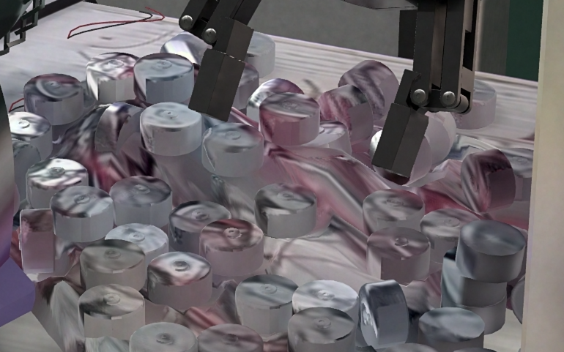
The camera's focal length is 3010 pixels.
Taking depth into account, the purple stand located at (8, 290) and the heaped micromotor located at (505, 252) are 7.2 in apart.
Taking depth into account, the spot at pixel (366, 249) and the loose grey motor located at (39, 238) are 4.9 in apart.
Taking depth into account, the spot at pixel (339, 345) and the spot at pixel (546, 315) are 9.0 in apart.
